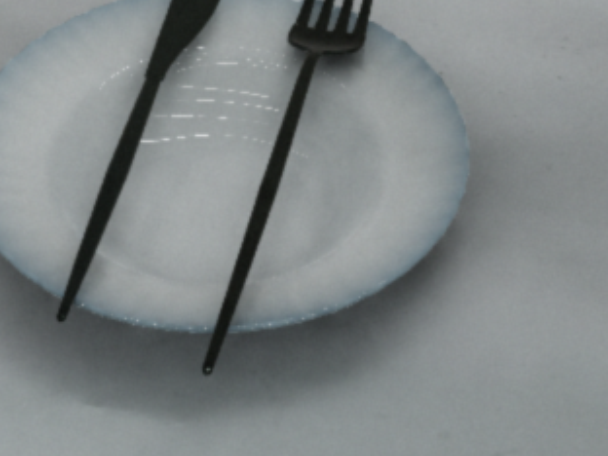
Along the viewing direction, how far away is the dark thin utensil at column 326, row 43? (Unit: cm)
Around 119.1 cm
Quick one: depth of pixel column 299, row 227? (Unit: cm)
Around 117.0 cm
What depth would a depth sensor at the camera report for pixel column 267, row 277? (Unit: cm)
Around 115.0 cm
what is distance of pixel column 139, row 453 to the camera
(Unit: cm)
Around 109.8 cm
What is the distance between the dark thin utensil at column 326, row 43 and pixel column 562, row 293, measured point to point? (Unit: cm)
Around 12.9 cm
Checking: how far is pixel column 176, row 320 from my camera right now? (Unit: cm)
Around 109.3 cm
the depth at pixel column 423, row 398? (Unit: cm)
Around 111.7 cm
